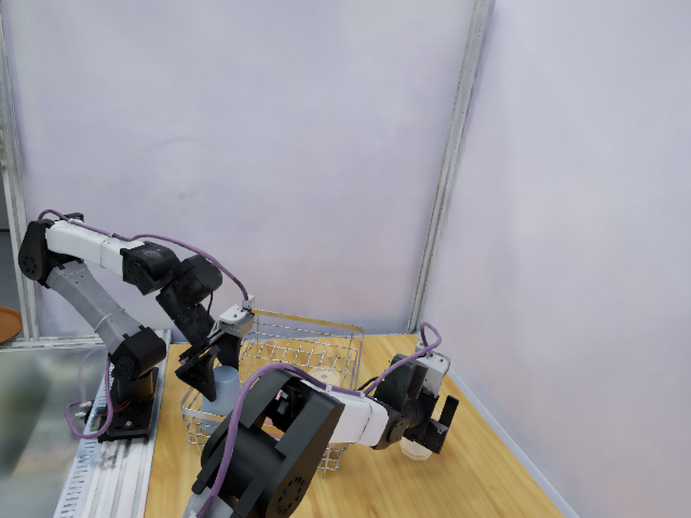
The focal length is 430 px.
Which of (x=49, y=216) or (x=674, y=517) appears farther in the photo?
(x=49, y=216)

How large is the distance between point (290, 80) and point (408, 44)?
312 mm

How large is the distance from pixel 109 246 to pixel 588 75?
93.0 centimetres

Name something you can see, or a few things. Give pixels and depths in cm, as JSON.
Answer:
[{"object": "silver wire dish rack", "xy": [266, 312], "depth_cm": 111.8}]

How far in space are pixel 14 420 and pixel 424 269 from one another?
3.403 ft

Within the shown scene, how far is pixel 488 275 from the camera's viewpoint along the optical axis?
1.070 m

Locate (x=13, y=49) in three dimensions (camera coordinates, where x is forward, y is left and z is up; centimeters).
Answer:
(88.4, 68.0, 43.0)

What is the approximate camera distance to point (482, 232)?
3.616 feet

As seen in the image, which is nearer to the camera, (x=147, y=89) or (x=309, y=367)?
(x=147, y=89)

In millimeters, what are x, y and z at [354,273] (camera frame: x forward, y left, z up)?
(1281, -27, -43)

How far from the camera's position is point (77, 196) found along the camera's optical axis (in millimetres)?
1007

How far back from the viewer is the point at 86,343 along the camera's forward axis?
3.569ft

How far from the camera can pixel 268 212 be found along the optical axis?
1143 millimetres

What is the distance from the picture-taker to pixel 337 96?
1.084 meters

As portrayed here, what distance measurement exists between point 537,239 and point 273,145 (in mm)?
659

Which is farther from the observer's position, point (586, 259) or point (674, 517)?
point (586, 259)

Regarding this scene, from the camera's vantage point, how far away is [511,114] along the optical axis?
3.335ft

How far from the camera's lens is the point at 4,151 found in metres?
0.918
